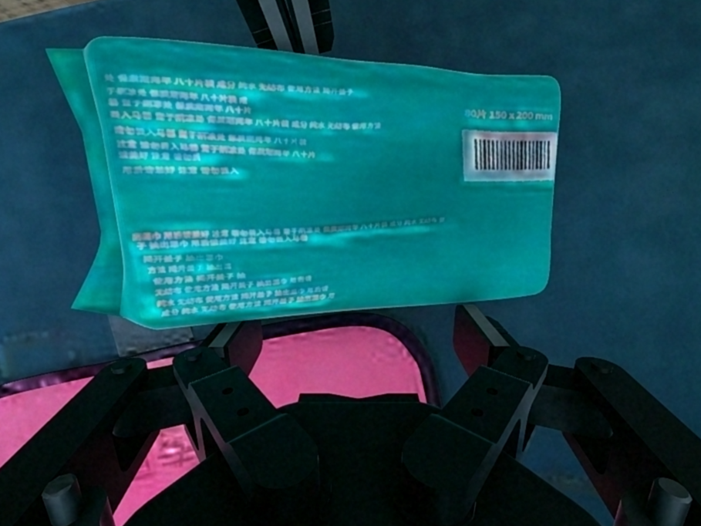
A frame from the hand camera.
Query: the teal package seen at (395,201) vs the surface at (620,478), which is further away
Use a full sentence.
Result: Of the teal package seen at (395,201) and the surface at (620,478), the one with the larger depth is the teal package seen at (395,201).
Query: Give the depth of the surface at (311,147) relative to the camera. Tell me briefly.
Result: The surface at (311,147) is at a depth of 11.5 cm.
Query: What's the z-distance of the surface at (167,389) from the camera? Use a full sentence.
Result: The distance from the camera to the surface at (167,389) is 9.6 cm.
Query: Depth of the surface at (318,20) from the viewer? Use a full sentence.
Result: The surface at (318,20) appears at a camera distance of 11.6 cm.
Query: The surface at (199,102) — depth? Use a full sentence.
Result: Measured from the camera, the surface at (199,102) is 10.5 cm away.
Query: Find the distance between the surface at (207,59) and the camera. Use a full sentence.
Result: Measured from the camera, the surface at (207,59) is 10.5 cm away.
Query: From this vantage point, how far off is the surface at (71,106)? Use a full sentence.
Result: By my estimate, the surface at (71,106) is 11.7 cm from the camera.
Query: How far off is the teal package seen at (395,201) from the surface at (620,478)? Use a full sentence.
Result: The distance separating the surface at (620,478) and the teal package seen at (395,201) is roughly 9.8 cm.
